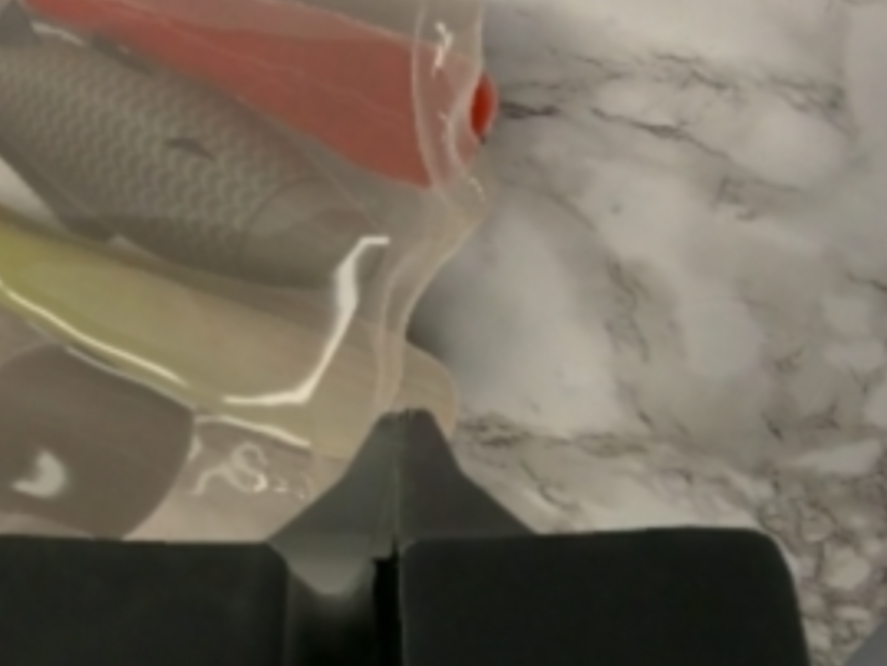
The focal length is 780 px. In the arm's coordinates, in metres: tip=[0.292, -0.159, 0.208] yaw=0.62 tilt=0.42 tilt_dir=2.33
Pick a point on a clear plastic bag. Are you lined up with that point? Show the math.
Clear plastic bag: at (156, 140)
Where the gripper would land: (432, 208)
Error right in the picture ≈ -0.055 m
Error up in the picture ≈ 0.045 m
Picture right, in the arm's axes = (cos(yaw), sin(yaw)) = (cos(0.62), sin(0.62)) = (0.814, 0.581)
Picture up, in the arm's axes = (-sin(yaw), cos(yaw)) = (-0.581, 0.814)
Move = error right * picture right + error up * picture up = -0.055 * (0.814, 0.581) + 0.045 * (-0.581, 0.814) = (-0.071, 0.005) m
Goal = tip + move = (0.292, -0.159) + (-0.071, 0.005) = (0.221, -0.154) m
Distance to move = sqrt((-0.071)^2 + 0.005^2) = 0.071 m
Lined up (within 0.02 m)? 0.071 >= 0.02, so no
